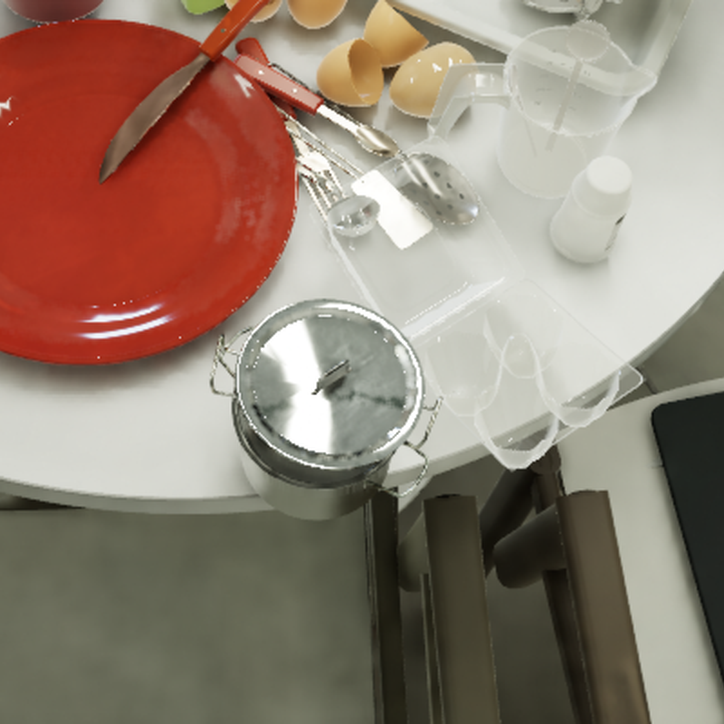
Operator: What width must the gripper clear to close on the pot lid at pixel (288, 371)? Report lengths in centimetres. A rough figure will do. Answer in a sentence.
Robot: My estimate is 10 cm.
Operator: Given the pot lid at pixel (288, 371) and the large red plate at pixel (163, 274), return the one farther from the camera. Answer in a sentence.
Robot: The farther one is the large red plate.
